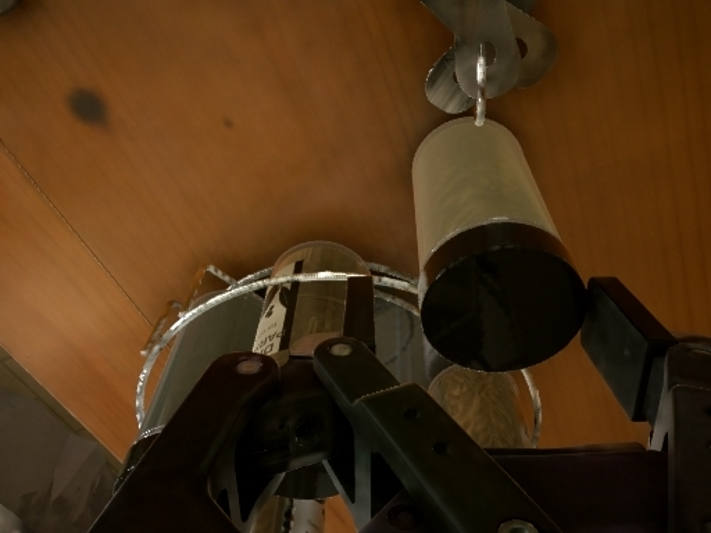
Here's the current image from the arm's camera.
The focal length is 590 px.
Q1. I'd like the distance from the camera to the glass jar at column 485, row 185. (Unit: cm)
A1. Approximately 17.7 cm

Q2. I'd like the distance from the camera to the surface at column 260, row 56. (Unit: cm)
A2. Approximately 21.3 cm

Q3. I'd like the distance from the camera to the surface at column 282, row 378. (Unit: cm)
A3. Approximately 12.2 cm

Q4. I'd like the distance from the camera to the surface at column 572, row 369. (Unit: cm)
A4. Approximately 29.8 cm

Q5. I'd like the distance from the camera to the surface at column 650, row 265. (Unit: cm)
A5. Approximately 25.9 cm

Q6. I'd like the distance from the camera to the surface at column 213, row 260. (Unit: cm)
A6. Approximately 26.7 cm

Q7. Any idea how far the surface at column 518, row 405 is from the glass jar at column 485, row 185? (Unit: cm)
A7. Approximately 12.7 cm

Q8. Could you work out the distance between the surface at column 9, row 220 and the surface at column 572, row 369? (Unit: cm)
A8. Approximately 27.4 cm

